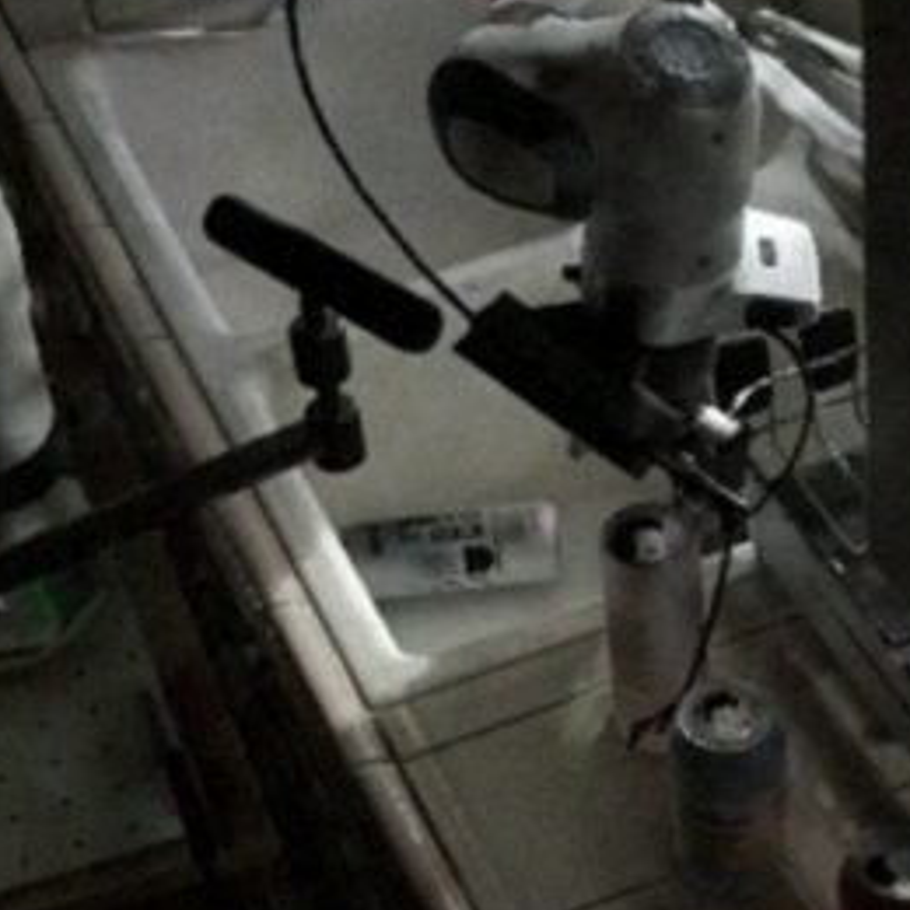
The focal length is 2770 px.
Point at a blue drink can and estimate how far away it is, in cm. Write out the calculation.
Location: (747, 848)
Edge pixels: (672, 807), (790, 799)
Apparent size = sqrt((790 - 672)^2 + (807 - 799)^2) = 118 px
True size ≈ 6.6 cm
Distance from the camera = focal length * true size / apparent size = 2770 * 6.6 / 118 = 154.9 cm
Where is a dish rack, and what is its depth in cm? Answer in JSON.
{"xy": [796, 568], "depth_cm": 164.7}
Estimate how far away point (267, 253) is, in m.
1.520
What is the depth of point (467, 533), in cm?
202.9
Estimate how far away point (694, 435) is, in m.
1.612
